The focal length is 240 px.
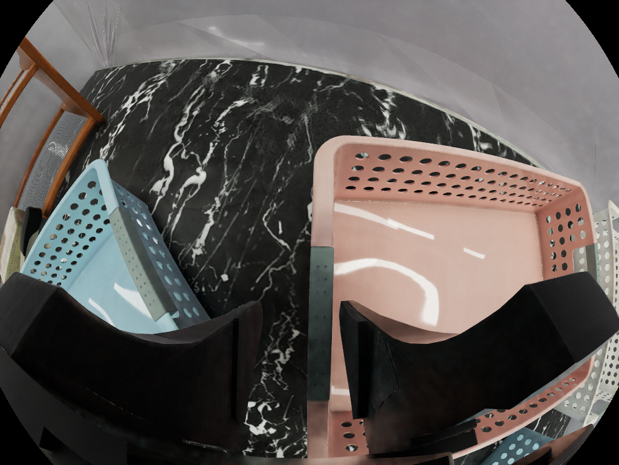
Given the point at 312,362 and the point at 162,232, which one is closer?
the point at 312,362

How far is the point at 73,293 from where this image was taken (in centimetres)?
18.6

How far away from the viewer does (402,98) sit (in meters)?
0.235

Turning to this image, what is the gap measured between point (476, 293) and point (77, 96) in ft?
1.730

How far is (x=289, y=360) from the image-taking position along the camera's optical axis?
17.9cm

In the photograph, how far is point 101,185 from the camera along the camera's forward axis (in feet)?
0.412

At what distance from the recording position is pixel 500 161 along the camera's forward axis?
0.416 ft

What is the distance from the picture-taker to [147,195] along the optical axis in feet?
0.695

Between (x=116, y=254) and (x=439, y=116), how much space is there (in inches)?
15.63

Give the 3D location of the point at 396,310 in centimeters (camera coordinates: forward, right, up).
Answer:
(18.5, 7.4, -6.6)

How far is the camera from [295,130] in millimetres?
224

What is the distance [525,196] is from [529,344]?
0.249 m

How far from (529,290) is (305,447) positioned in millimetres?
241

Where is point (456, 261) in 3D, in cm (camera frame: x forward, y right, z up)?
(19.3, 13.8, -2.7)

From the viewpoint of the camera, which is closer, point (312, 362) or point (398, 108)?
point (312, 362)

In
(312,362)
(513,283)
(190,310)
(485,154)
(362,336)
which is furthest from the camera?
(513,283)

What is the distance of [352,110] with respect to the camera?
230 mm
